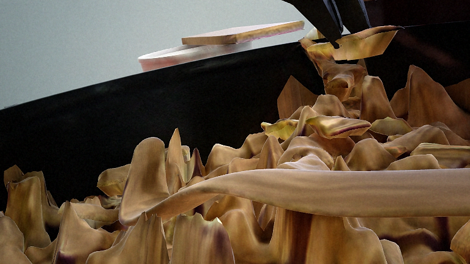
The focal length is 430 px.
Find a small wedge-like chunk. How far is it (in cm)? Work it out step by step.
Location: (343, 129)
Edge pixels: (310, 126), (368, 129)
Size in pixels = √((368 - 310)² + (129 - 126)²) = 58 px
Physical size ≈ 2.6 cm
Depth = focal length × physical size / size in pixels = 430 × 2.6 / 58 = 19.3 cm
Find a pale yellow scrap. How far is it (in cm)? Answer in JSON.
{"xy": [376, 46], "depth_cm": 17.3}
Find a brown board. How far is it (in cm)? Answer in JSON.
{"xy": [237, 37], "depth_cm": 93.8}
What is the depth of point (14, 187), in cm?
21.8
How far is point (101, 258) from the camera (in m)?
0.14
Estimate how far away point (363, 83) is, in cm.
22.8
